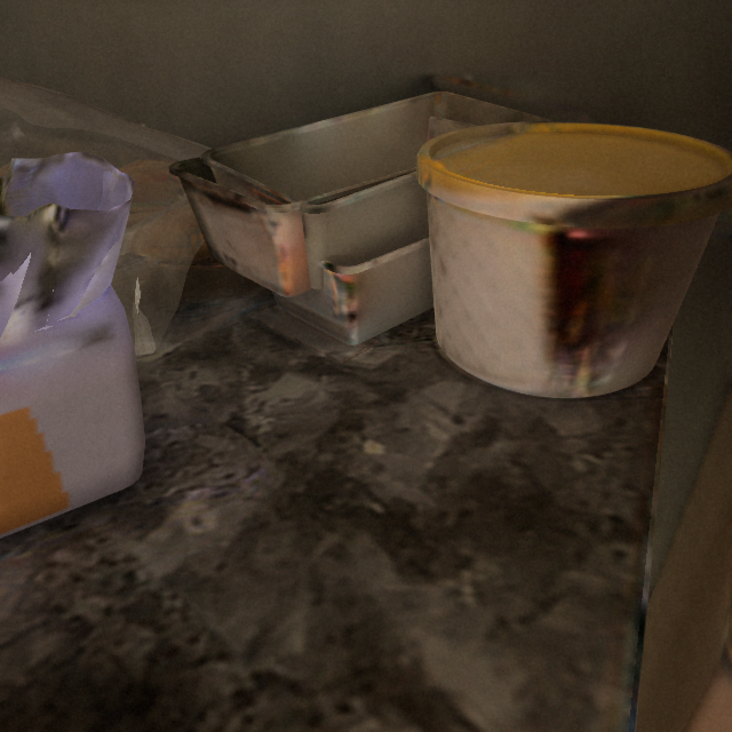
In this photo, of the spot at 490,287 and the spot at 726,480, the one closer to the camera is the spot at 490,287.
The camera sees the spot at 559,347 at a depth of 0.366 meters.
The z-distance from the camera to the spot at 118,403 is 0.309 meters.
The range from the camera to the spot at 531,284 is 0.346 meters.
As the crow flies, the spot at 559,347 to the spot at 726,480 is 0.204 meters.
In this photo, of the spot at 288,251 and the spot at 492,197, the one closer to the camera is the spot at 492,197.
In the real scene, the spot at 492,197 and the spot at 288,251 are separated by 0.138 meters, point to point.
